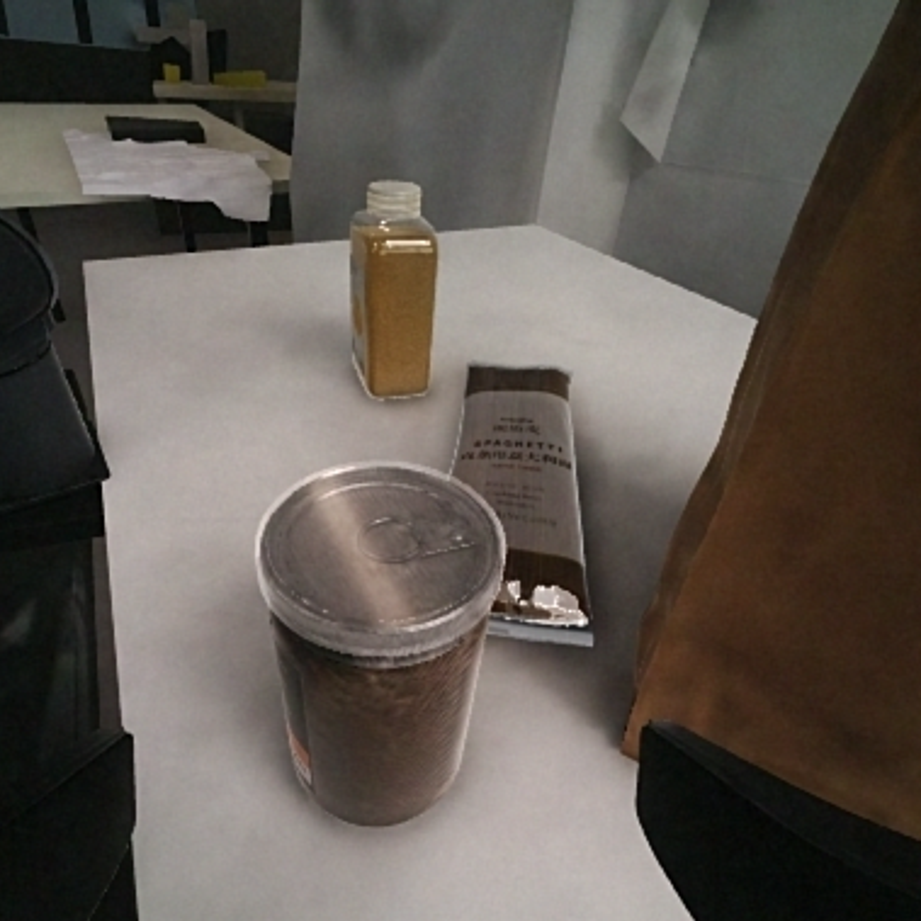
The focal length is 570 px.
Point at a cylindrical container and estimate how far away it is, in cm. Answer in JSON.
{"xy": [387, 538], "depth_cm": 17.2}
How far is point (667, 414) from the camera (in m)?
0.488
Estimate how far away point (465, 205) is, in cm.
97.1
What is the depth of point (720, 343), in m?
0.612
